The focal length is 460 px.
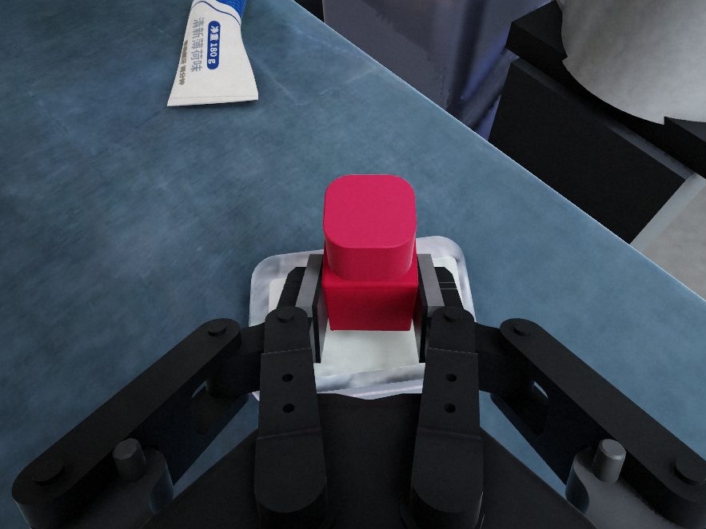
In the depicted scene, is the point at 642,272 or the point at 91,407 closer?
the point at 91,407

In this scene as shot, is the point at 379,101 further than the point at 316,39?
No

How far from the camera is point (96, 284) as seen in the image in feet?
0.781

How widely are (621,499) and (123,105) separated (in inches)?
13.15

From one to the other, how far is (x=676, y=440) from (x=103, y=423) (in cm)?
11.9

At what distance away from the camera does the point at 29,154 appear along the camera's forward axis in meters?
0.286

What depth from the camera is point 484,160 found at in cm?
27.3

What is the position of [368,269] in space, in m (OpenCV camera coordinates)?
(0.005, 0.001, 0.142)

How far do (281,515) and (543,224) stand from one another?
8.55 inches

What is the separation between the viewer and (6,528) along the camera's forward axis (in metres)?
0.185

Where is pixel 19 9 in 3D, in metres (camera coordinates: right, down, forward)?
(-0.263, -0.202, 0.367)

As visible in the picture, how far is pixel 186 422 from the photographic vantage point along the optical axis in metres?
0.114

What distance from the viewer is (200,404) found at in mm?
131

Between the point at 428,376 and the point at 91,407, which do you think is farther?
the point at 91,407

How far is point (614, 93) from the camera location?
271 millimetres

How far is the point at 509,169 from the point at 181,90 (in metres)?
0.214

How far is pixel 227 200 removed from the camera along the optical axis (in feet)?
0.863
